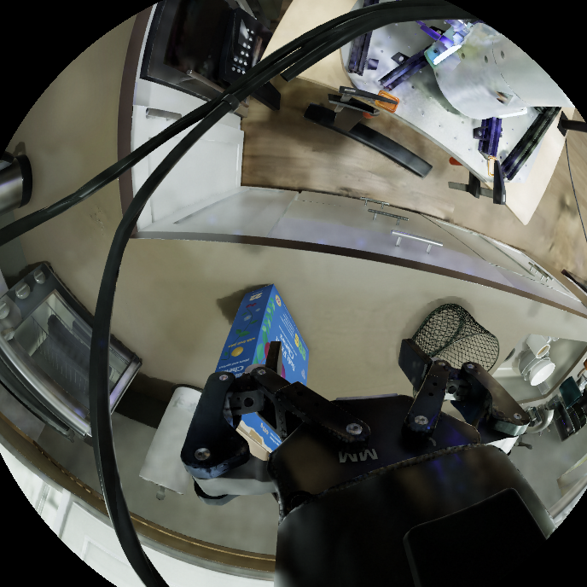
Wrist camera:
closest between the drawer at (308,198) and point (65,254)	point (65,254)
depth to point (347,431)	2.5in
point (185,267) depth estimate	15.3in
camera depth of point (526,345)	26.5in
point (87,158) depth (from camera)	10.7in
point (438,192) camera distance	40.4in
